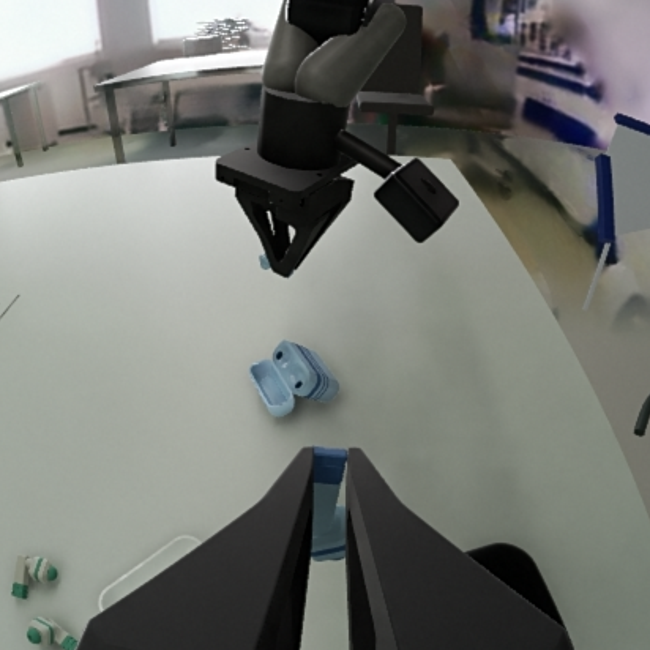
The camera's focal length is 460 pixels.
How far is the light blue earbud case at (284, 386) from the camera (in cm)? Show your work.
Physical size: about 5.1 cm
Endpoints: (264, 402), (321, 359)
Size in the image = sqrt((321 - 264)^2 + (402 - 359)^2) = 71 px
Distance = focal length * physical size / size in the image = 460 * 5.1 / 71 = 33.0 cm
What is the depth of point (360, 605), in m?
0.084
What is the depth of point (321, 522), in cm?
11.1
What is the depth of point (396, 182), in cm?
24.4
